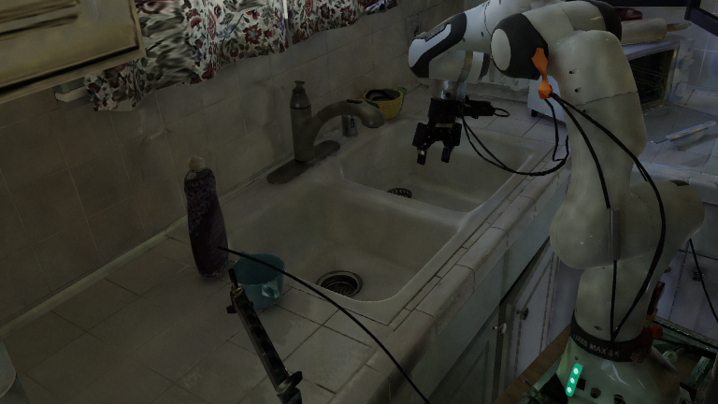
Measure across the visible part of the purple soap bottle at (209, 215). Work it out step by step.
True size ≈ 6.9 cm
Edge pixels: (187, 219), (222, 213)
Size in the image = √((222 - 187)² + (219 - 213)²) = 36 px
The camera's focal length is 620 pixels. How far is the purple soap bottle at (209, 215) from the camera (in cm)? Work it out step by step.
Distance = focal length · true size / size in the image = 620 · 6.9 / 36 = 118.8 cm
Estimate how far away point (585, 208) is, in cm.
90.9
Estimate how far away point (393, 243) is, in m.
1.510
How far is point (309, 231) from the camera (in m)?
1.577
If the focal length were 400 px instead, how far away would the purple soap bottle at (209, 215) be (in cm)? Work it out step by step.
Distance = focal length · true size / size in the image = 400 · 6.9 / 36 = 76.7 cm
